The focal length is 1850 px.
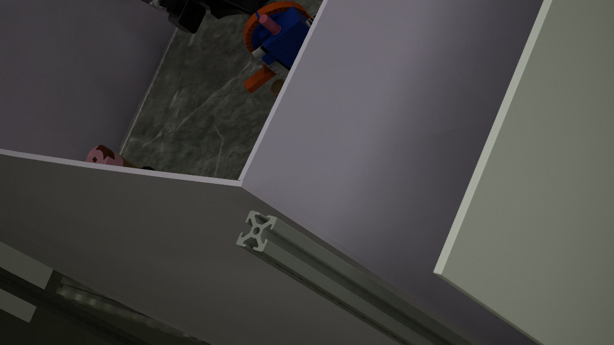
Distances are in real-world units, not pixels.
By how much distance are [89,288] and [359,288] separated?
4.653ft

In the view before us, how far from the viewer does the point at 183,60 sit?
298.6 centimetres

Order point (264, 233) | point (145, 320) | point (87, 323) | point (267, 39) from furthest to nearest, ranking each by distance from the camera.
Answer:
1. point (87, 323)
2. point (145, 320)
3. point (267, 39)
4. point (264, 233)

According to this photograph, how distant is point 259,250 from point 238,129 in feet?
4.619

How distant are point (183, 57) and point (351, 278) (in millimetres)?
1500

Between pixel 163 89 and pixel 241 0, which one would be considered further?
pixel 163 89

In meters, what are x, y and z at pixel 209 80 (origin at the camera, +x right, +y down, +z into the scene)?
(-0.155, -0.146, 2.933)

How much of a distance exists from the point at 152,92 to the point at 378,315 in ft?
4.872

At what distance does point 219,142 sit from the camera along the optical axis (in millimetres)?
2865

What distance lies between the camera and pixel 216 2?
2.633m

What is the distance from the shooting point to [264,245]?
1451 millimetres

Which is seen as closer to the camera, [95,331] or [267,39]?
[267,39]

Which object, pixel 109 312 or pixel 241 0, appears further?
pixel 109 312

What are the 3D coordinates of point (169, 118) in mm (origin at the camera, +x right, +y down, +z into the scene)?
(-219, -86, 2951)

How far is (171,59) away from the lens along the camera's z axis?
3.005 m

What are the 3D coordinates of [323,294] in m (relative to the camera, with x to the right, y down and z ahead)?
(0.014, 0.102, 1.544)

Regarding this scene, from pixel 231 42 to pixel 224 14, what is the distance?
32.0cm

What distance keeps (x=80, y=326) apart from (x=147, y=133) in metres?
0.465

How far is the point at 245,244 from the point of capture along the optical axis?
57.59 inches

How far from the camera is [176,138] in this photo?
292.4cm

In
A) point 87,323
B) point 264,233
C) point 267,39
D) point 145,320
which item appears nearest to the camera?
point 264,233

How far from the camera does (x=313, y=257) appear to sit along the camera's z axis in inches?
59.32

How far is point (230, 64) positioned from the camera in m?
2.920
